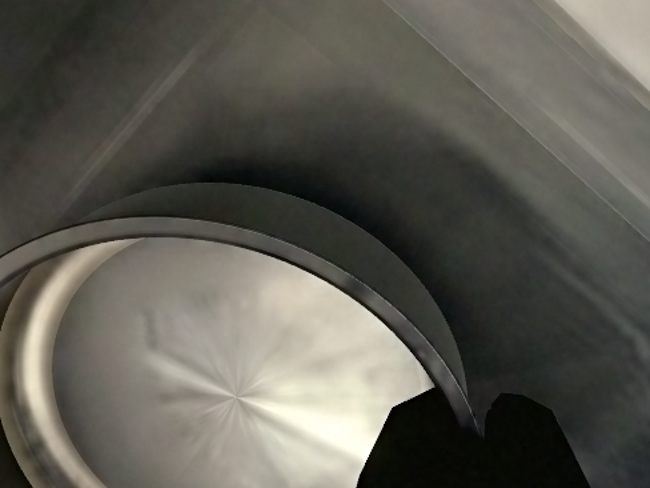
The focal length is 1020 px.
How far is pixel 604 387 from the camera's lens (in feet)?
0.696

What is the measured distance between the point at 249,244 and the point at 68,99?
0.193ft

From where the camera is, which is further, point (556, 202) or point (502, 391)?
point (502, 391)

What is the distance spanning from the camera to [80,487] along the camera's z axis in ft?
0.711

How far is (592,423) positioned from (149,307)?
0.095 metres

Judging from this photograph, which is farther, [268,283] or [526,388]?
[526,388]

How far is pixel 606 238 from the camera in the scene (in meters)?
0.196

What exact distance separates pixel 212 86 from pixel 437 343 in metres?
0.066

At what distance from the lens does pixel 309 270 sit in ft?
0.513

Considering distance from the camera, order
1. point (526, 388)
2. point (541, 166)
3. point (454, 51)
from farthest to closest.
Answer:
1. point (526, 388)
2. point (541, 166)
3. point (454, 51)

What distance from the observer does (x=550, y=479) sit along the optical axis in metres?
0.154

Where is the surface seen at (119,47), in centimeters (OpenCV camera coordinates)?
(-3.7, -3.6, 19.0)

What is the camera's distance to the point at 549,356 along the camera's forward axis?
0.692 ft

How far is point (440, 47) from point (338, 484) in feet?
0.370

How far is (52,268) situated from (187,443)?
4.3 centimetres

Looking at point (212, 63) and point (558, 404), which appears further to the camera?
point (558, 404)

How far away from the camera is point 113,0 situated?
0.181 meters

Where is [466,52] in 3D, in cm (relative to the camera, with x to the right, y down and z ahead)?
(1.7, -2.3, 11.8)

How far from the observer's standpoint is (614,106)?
0.118 metres

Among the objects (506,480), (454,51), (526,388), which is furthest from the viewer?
(526,388)

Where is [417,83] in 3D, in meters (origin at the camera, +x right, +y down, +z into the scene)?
(0.017, -0.030, 0.190)

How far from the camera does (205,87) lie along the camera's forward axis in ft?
0.647

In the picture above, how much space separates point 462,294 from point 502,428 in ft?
0.151
